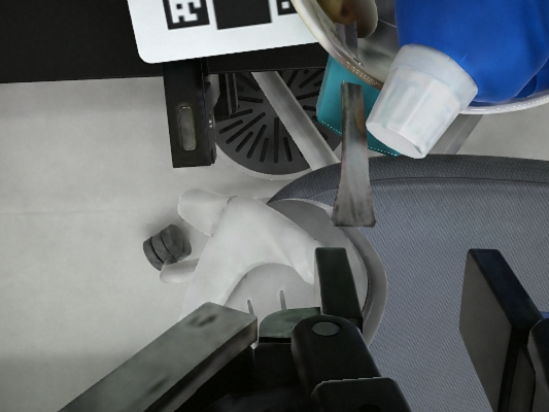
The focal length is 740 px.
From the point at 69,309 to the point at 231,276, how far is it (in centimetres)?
80.4

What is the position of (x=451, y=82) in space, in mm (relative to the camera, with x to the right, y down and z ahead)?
(47, -32, 194)

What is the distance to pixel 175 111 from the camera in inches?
11.54

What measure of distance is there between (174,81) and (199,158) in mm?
32

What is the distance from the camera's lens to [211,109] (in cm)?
31.3

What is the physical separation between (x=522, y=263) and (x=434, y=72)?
464 millimetres

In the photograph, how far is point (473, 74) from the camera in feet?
0.64

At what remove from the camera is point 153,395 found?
0.10m

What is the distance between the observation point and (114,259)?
125.2cm

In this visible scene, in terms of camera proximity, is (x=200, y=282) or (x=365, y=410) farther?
(x=200, y=282)

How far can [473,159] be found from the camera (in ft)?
1.99

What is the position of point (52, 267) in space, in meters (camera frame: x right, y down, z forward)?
(-0.376, 0.104, 1.261)

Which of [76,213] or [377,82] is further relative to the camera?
[76,213]

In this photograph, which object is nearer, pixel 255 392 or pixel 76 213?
pixel 255 392

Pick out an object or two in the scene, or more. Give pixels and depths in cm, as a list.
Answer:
- metal utensil [353, 155]: 21.5 cm

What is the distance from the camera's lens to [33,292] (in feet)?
4.20

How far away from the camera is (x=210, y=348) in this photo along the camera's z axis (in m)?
0.11

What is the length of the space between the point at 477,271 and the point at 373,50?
113 millimetres
